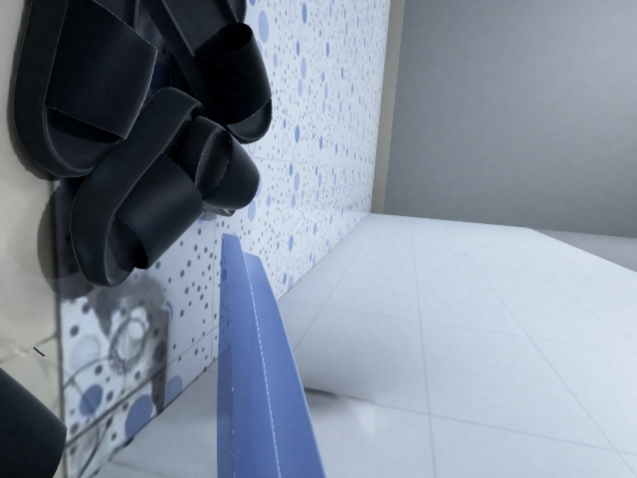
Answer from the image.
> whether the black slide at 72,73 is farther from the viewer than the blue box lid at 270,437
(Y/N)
Y
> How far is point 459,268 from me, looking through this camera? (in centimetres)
approx. 160.4 cm
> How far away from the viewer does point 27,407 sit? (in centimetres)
approx. 25.7 cm
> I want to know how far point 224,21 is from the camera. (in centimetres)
approx. 45.5 cm
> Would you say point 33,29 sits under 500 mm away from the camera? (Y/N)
Y
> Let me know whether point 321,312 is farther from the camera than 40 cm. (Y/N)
Y
